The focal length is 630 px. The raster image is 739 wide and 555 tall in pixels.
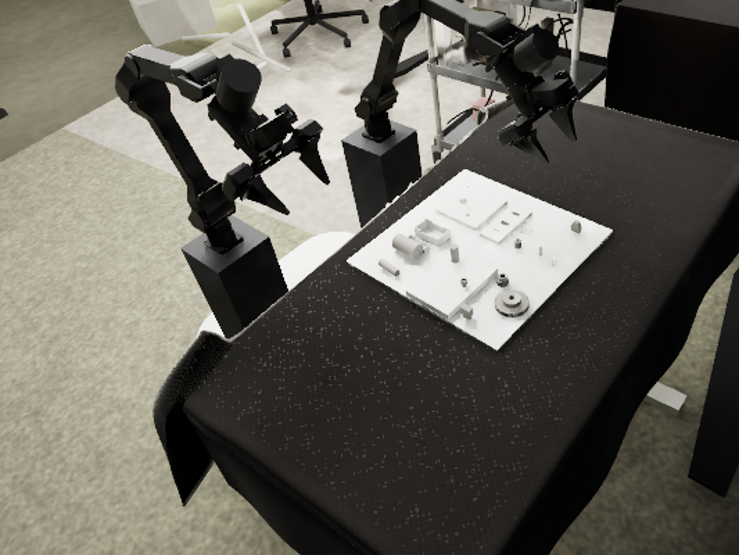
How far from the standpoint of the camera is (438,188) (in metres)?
1.439

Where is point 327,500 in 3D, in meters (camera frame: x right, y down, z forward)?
(-0.060, 0.326, 0.937)

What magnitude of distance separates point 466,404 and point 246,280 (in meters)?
0.618

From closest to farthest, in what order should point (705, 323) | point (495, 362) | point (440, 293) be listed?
point (495, 362), point (440, 293), point (705, 323)

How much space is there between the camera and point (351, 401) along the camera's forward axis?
3.470 ft

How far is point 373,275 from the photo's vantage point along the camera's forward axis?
1257 millimetres

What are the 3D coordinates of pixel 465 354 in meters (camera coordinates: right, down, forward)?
(0.166, 0.133, 1.088)

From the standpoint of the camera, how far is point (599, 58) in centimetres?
237.1

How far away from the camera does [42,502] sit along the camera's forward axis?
1.966m

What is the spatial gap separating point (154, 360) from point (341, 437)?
147.9 cm

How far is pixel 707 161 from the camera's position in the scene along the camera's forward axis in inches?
53.25

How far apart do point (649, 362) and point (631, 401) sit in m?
0.083

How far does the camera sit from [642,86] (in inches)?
85.27

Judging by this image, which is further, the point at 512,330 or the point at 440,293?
the point at 440,293

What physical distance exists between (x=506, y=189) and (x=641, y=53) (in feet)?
3.626

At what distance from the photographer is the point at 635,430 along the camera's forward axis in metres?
1.786

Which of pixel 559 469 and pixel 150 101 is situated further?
pixel 150 101
